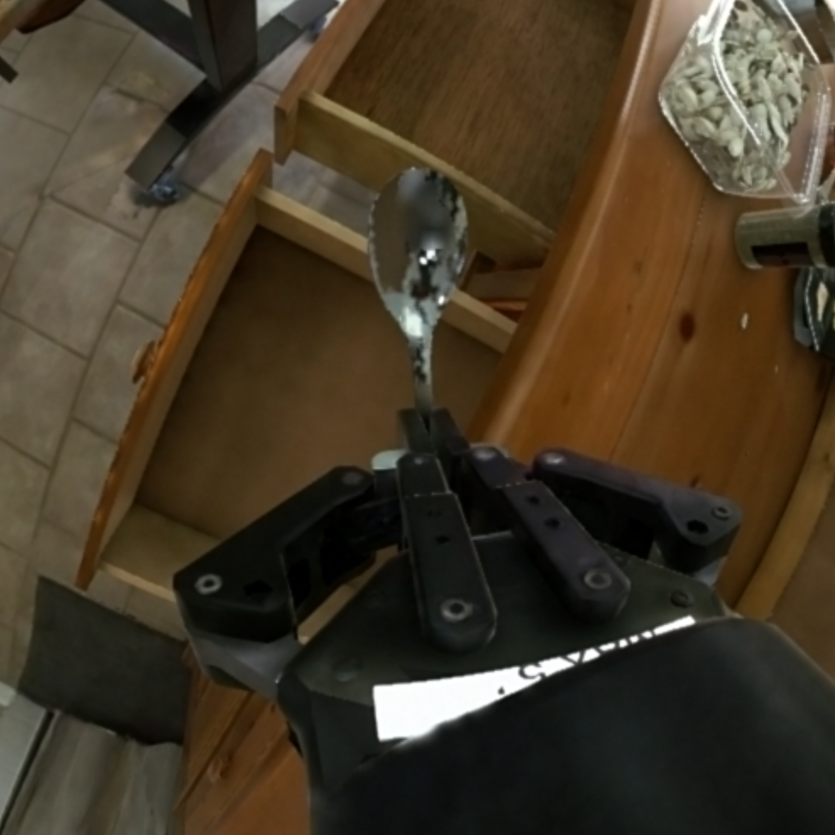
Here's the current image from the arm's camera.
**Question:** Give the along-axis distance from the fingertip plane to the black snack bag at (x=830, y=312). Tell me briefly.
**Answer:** Something like 10.2 cm.

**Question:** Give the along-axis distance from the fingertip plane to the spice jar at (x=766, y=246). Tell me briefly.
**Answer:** Something like 8.6 cm.

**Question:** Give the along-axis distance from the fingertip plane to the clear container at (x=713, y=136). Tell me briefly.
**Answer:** Something like 8.6 cm.

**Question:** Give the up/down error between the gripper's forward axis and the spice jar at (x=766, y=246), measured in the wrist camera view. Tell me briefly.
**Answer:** A correction of 8.0 cm up.

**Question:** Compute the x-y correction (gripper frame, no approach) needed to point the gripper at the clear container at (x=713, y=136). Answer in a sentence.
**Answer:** Move 21.1 cm to the right and 14.7 cm up.

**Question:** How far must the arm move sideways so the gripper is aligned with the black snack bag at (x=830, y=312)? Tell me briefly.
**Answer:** 41.8 cm to the right, roughly.

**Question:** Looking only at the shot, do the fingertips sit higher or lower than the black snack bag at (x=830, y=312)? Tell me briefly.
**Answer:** In the shot, the fingertips appear lower than the black snack bag at (x=830, y=312).

